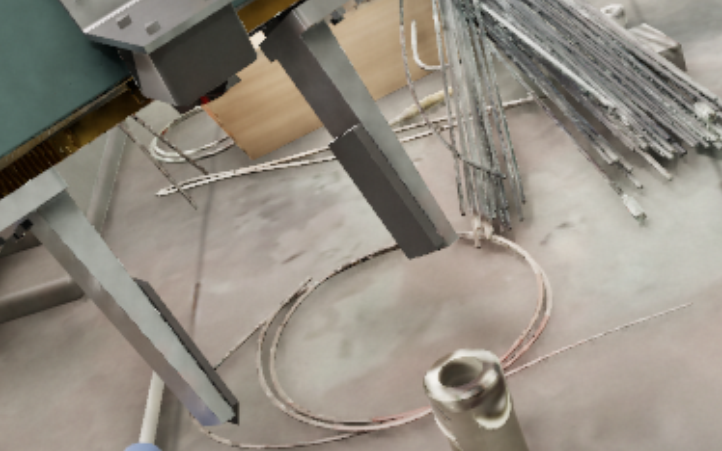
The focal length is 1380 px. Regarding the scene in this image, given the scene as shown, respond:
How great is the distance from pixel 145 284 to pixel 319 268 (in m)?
0.179

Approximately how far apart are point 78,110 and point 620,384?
0.176 metres

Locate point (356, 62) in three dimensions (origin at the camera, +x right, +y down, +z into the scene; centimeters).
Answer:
(-0.2, -7.3, 62.6)

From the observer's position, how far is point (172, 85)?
0.327 meters

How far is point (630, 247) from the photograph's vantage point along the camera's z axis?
0.469 metres

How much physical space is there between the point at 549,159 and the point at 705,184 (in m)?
0.073

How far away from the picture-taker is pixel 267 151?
0.627 metres

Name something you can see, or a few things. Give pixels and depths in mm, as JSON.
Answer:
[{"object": "coiled cable", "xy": [302, 291], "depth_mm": 515}, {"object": "metal socket", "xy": [460, 411], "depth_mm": 361}]

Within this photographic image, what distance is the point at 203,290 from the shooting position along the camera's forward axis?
0.545 m

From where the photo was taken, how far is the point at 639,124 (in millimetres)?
508

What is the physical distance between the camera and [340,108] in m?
0.385

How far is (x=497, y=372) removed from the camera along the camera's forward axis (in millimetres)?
363

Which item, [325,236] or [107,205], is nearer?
[325,236]

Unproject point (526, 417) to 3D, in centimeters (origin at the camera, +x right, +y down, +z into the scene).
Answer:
(5.0, 5.8, 41.3)

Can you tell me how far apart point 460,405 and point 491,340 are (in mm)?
94

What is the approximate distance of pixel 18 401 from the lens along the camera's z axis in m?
0.522
